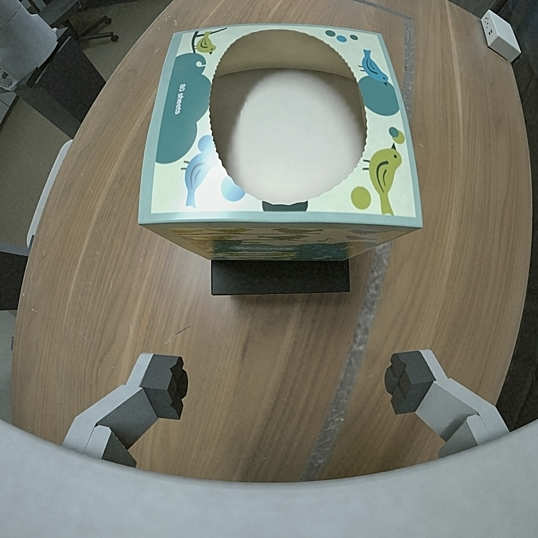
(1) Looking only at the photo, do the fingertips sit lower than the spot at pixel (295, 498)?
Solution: No.
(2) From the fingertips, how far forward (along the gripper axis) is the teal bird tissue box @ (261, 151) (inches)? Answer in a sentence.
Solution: The along-axis distance from the fingertips to the teal bird tissue box @ (261, 151) works out to 2.9 inches.
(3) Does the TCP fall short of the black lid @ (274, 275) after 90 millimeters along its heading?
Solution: yes
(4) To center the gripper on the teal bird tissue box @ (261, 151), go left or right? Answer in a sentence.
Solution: Compared with the jaws, the teal bird tissue box @ (261, 151) is off to the left.
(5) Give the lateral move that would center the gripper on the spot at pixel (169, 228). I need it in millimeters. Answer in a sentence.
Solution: The off-center distance of the spot at pixel (169, 228) from the gripper centerline is 47 millimeters to the left.
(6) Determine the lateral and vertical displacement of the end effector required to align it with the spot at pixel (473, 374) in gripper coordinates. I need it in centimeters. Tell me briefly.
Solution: Shift 27.1 centimeters to the right and 18.6 centimeters down.
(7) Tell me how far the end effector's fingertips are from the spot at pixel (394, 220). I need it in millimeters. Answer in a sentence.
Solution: The spot at pixel (394, 220) sits 66 millimeters from the gripper's fingertips.
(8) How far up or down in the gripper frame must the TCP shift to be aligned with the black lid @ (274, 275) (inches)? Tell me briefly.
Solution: Move the gripper 1.3 inches down.
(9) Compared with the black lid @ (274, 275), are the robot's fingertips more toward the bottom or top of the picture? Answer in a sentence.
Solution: The robot's fingertips are closer to the bottom edge than the black lid @ (274, 275).
